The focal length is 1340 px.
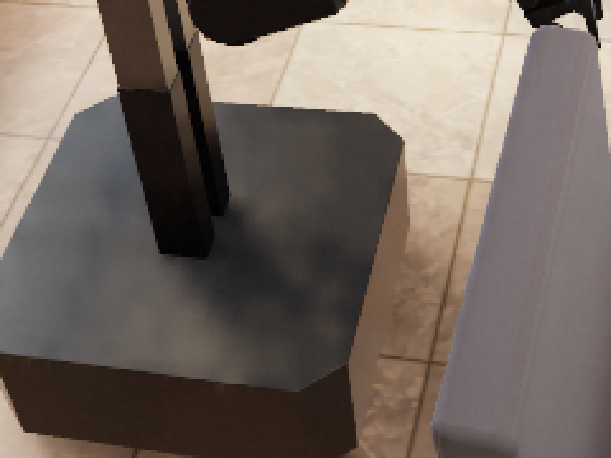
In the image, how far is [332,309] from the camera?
2.03 m

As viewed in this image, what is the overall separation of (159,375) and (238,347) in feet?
0.41

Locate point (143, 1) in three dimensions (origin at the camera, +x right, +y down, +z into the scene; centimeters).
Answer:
(-21.6, -30.3, 176.5)

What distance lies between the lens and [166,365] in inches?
78.25

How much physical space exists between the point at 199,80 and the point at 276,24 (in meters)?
0.60

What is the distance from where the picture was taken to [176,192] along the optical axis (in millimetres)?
2026

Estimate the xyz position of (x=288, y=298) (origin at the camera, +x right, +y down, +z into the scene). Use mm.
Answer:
(-26, 107, 2053)

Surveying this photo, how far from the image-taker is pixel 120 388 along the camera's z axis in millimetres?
2027

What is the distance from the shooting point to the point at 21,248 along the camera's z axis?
2186 millimetres

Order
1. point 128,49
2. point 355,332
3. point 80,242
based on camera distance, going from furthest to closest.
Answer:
1. point 80,242
2. point 355,332
3. point 128,49

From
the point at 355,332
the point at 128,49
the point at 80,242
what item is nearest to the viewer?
the point at 128,49

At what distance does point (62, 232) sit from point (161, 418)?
1.194 ft

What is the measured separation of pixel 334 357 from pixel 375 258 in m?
0.21

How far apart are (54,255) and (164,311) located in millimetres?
233

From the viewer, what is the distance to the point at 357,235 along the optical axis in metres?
2.13

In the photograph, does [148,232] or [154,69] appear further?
[148,232]

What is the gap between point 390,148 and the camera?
226.1cm

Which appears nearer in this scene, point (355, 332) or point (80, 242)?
point (355, 332)

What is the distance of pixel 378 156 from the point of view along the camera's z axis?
2251 millimetres

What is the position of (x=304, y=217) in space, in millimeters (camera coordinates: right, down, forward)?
(-2, -19, 2170)

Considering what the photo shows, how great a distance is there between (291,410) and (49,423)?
43.3 cm

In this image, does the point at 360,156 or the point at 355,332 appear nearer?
the point at 355,332

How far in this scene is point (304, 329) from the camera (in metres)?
2.01
